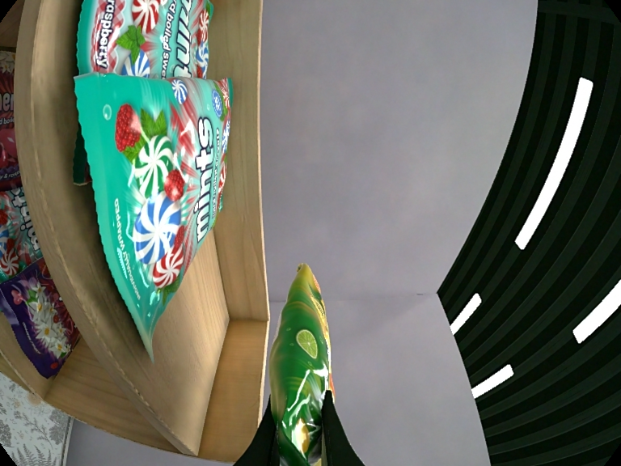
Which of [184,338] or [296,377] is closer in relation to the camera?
[296,377]

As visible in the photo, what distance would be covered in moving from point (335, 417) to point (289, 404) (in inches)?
0.98

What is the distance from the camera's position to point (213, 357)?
23.3 cm

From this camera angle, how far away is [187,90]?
0.351 ft

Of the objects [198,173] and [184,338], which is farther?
[184,338]

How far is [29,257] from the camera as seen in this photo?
0.15 meters

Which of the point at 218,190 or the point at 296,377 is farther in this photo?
the point at 218,190

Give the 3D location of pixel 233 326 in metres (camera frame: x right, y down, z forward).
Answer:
(-0.097, 0.118, 0.301)

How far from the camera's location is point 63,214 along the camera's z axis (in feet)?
0.21

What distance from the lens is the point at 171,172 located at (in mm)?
108

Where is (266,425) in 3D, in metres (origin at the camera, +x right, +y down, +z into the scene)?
(-0.015, 0.067, 0.071)

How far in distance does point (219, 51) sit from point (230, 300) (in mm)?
275

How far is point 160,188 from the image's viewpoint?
10.2cm

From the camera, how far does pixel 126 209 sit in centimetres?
8.3

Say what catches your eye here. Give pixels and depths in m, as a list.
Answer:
- teal candy bag (183, 148): 0.113 m
- yellow green candy bag (304, 316): 0.114 m

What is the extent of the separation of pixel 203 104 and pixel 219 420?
0.825 ft

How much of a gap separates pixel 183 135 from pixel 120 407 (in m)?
0.27

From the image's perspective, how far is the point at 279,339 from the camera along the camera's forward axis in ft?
0.33
